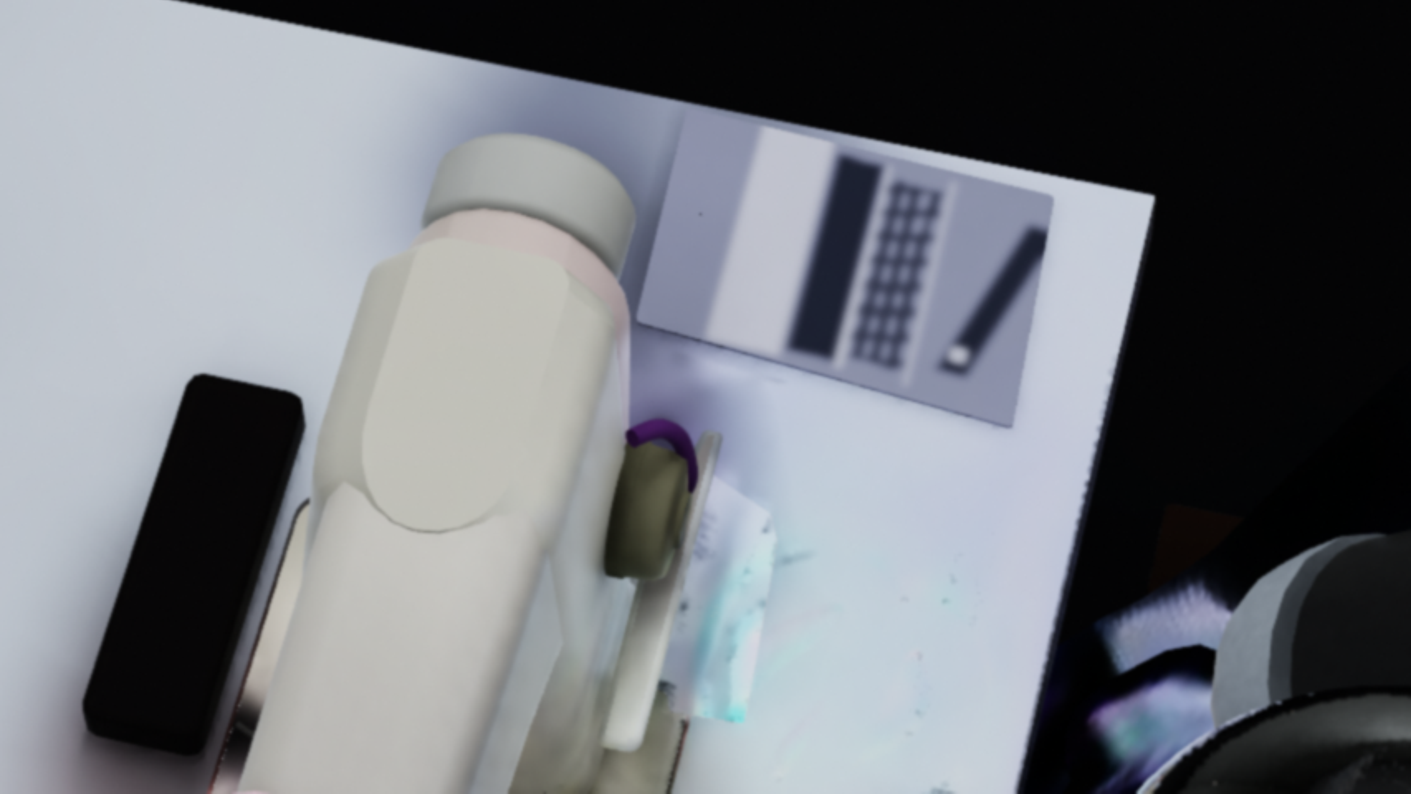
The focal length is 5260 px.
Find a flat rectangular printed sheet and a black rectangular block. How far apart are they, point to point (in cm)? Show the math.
Flat rectangular printed sheet: pixel (731, 268), depth ≈ 225.8 cm
Black rectangular block: pixel (250, 445), depth ≈ 219.7 cm
Gap in the image plane ≈ 21.6 cm
Depth gap = 225.8 - 219.7 = 6.1 cm
Total distance = √(gap in the image plane² + depth gap²) = √(21.6² + 6.1²) = 22.4 cm
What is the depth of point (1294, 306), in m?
3.095
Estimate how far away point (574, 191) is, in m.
2.004
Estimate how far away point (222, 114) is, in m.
2.307
